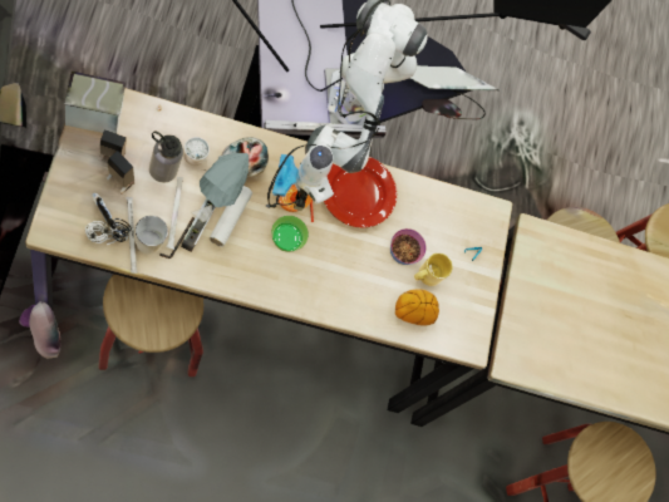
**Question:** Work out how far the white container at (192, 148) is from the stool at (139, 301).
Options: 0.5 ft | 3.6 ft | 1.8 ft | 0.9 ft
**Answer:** 1.8 ft

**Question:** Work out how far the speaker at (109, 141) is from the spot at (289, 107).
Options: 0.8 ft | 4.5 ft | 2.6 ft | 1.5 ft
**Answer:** 2.6 ft

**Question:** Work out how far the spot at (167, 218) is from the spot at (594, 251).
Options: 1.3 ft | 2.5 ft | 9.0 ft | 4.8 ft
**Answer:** 4.8 ft

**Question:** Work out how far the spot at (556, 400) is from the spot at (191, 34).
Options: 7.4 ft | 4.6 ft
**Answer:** 7.4 ft

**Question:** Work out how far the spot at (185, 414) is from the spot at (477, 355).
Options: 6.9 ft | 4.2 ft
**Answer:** 4.2 ft

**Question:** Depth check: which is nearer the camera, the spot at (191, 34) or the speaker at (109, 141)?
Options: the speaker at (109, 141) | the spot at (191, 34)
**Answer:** the speaker at (109, 141)

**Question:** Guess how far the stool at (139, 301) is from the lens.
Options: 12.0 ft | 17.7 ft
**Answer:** 12.0 ft

